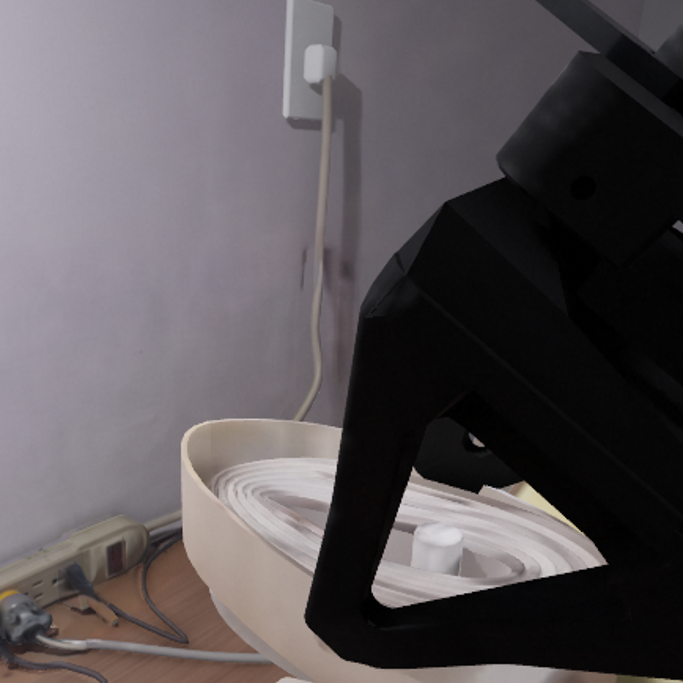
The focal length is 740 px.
Where along the depth axis is the spot at pixel <450, 505>, counting from the camera? Roughly is fine. Maybe 18 cm.
Where along the depth axis is the spot at pixel <677, 95>, counting from the camera? Roughly is fine. Maybe 10 cm.
Where along the depth axis is the spot at pixel <611, 369>, counting from the camera? Roughly is fine. Maybe 8 cm.
